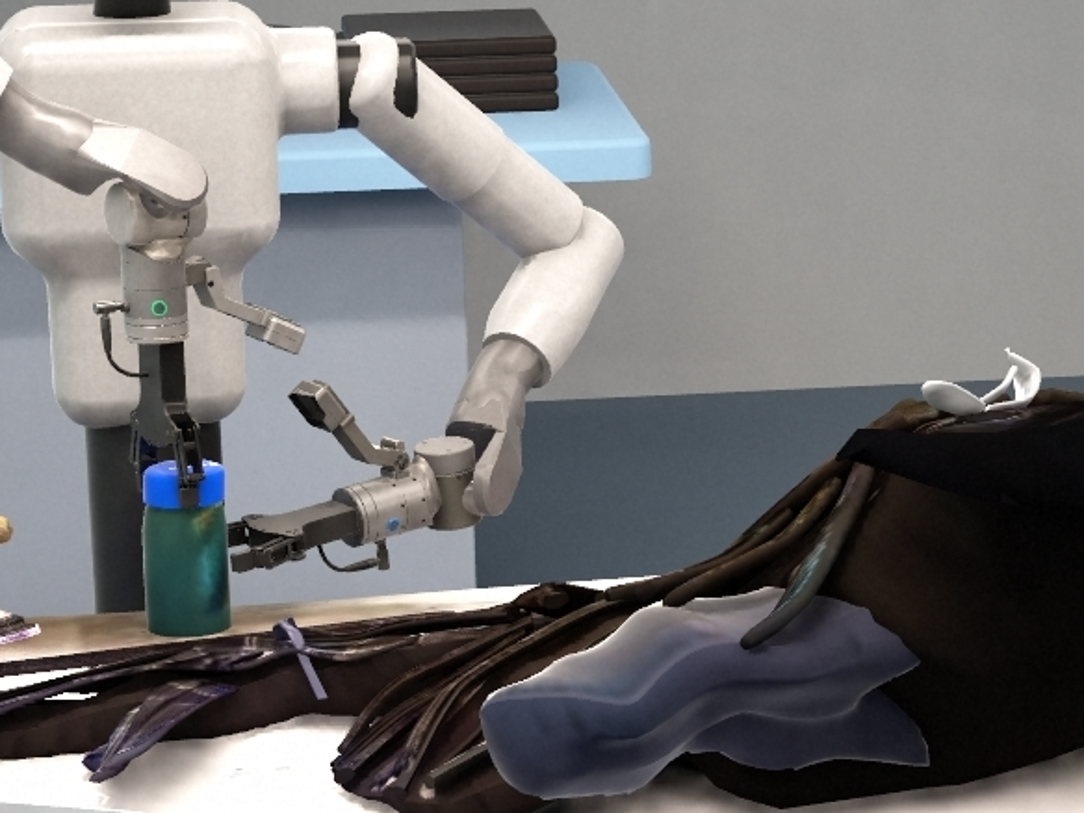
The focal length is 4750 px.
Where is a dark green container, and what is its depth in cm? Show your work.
Pixel: (175, 583)
Endpoints: (142, 572), (228, 568)
Apparent span = sqrt((228 - 142)^2 + (572 - 568)^2) = 86 px
Actual span: about 7.7 cm
Distance from the camera = focal length * actual span / apparent span = 4750 * 7.7 / 86 = 425.3 cm
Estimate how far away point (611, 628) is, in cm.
391.0
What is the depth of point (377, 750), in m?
3.827
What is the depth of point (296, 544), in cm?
436.8
